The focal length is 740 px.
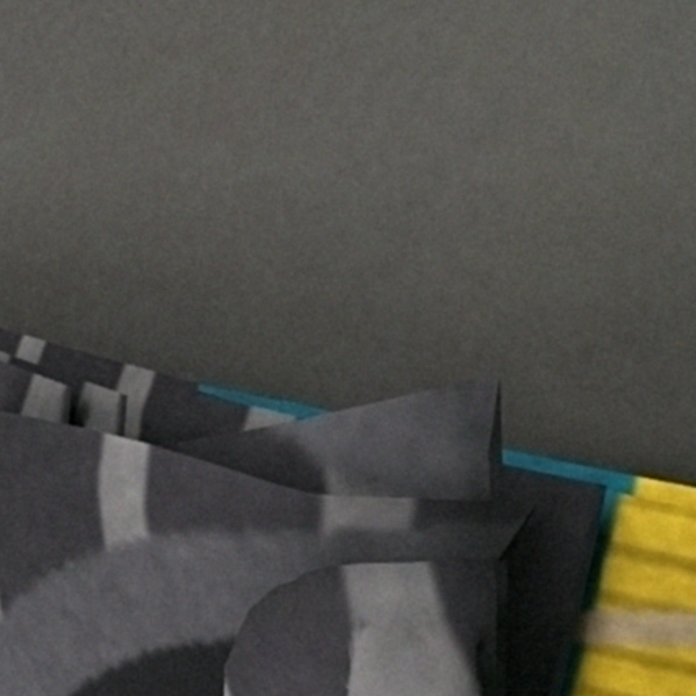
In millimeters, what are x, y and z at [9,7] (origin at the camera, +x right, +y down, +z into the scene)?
(-94, -90, 172)

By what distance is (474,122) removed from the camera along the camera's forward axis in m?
0.117

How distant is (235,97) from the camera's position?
137 millimetres

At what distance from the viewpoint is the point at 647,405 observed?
0.104 m

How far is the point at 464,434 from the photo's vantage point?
64 millimetres

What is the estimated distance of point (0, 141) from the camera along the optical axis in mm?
168

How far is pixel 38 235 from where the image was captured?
0.159 meters

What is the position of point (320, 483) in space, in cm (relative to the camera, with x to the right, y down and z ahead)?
(-0.3, 1.2, 6.5)

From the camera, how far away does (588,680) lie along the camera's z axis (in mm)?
88

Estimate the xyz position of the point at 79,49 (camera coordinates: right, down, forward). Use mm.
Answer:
(-65, -69, 158)

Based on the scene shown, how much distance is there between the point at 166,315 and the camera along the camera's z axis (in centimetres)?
14.1

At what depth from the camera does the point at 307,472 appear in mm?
66
